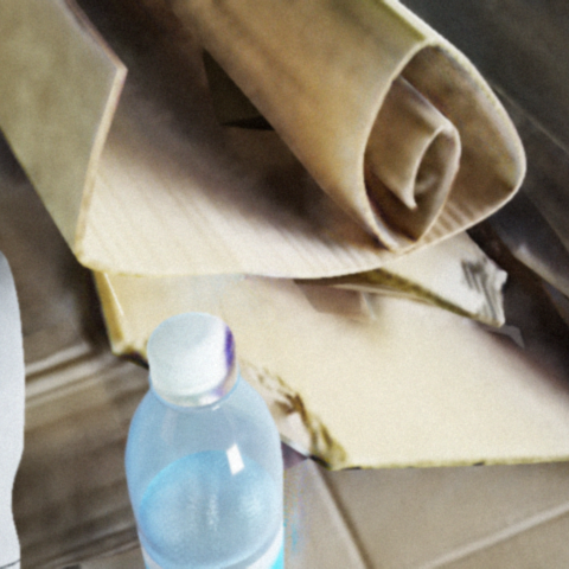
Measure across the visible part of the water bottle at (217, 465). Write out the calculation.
Real size ≈ 6.2 cm
Edge pixels: (124, 465), (283, 465)
Size in pixels = 283 − 124 = 159 px
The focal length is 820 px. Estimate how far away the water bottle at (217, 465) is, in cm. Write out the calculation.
Distance = focal length × real size ÷ size in pixels = 820 × 6.2 ÷ 159 = 32.0 cm
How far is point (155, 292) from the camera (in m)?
0.400
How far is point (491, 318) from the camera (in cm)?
44.5
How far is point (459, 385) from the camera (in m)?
0.467
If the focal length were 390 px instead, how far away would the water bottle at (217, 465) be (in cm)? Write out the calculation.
Distance = focal length × real size ÷ size in pixels = 390 × 6.2 ÷ 159 = 15.2 cm
